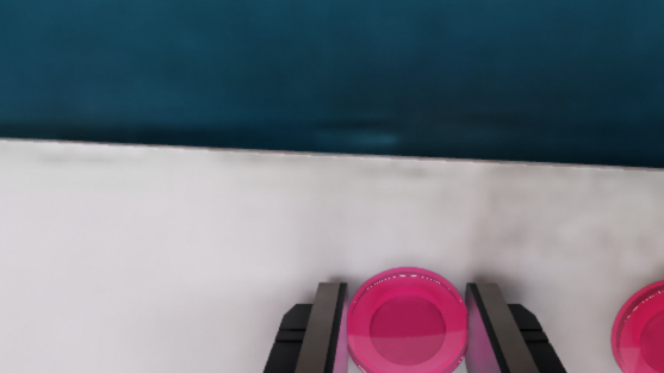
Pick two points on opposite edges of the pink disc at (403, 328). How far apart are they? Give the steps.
Real span ≈ 2.8 cm
Edges: (346, 328), (468, 328)
Span in the image = 468 - 346 = 122 px
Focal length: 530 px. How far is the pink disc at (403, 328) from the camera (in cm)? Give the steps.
Depth = focal length × real span / span in the image = 530 × 2.8 / 122 = 12.2 cm
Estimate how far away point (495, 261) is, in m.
0.129
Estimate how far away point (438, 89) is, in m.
0.125
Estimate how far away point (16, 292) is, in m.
0.129
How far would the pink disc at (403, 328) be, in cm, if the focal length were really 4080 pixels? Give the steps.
Depth = focal length × real span / span in the image = 4080 × 2.8 / 122 = 93.6 cm
